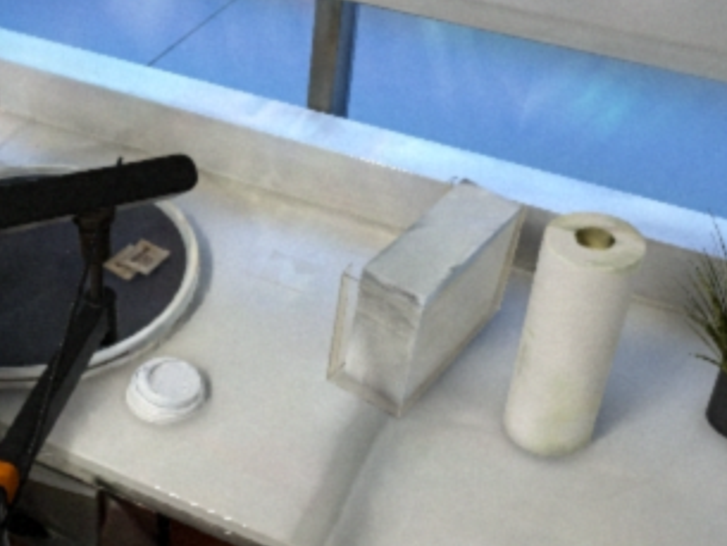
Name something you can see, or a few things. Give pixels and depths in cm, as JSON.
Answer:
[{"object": "kitchen roll", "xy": [570, 280], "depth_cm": 106.2}, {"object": "clear towel holder", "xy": [370, 361], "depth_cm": 121.4}, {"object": "white cup lid", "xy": [179, 392], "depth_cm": 119.5}]

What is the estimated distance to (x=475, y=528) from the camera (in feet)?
3.71

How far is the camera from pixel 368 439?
1.21m

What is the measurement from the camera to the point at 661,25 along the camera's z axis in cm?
130.9

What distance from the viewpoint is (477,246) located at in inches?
48.11

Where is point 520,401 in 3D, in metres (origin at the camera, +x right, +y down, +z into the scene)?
(0.174, 0.144, 1.193)

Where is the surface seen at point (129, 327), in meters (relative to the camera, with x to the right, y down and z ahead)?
(-0.301, 0.070, 1.273)

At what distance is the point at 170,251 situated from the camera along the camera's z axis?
1.40 m

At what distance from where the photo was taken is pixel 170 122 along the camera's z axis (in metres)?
1.57

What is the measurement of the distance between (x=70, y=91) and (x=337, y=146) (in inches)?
18.32

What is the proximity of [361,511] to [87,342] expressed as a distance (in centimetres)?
48.9

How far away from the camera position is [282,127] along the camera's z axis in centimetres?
153.0

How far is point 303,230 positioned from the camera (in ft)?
4.93
